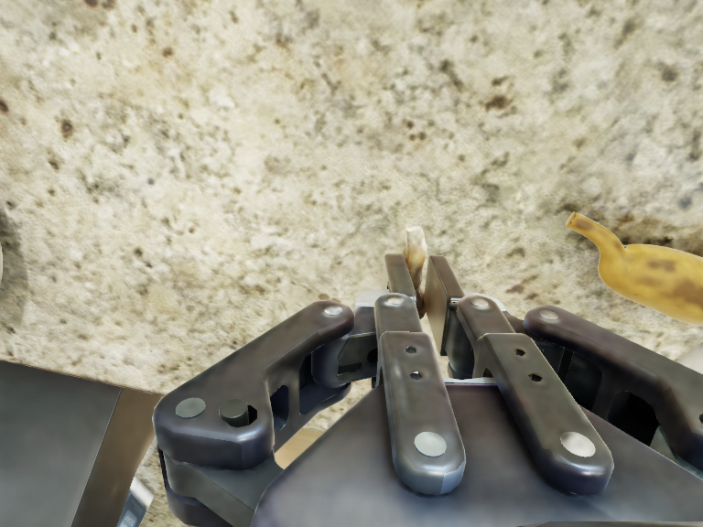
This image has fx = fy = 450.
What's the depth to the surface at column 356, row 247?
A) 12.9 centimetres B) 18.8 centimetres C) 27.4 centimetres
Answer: C) 27.4 centimetres
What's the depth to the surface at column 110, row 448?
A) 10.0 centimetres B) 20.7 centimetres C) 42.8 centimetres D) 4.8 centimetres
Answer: C) 42.8 centimetres
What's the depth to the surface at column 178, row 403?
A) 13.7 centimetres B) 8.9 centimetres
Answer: B) 8.9 centimetres
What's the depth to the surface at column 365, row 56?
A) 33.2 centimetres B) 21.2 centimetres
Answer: B) 21.2 centimetres
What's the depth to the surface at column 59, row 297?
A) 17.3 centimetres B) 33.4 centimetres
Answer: B) 33.4 centimetres
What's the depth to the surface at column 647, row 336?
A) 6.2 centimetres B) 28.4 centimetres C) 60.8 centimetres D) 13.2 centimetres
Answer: B) 28.4 centimetres
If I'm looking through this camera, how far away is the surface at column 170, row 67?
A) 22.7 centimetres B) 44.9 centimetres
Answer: A) 22.7 centimetres
